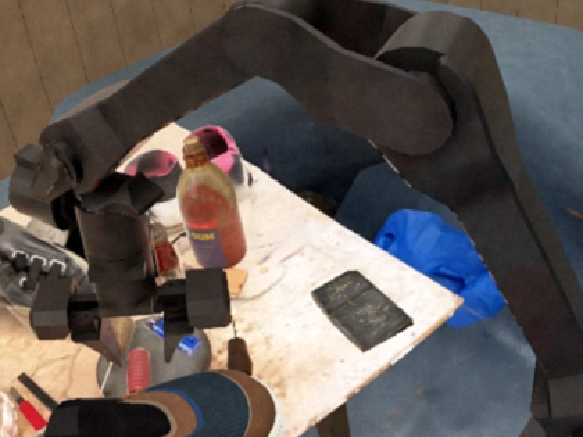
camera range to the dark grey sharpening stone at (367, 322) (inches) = 22.3
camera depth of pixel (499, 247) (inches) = 10.3
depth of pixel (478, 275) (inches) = 39.4
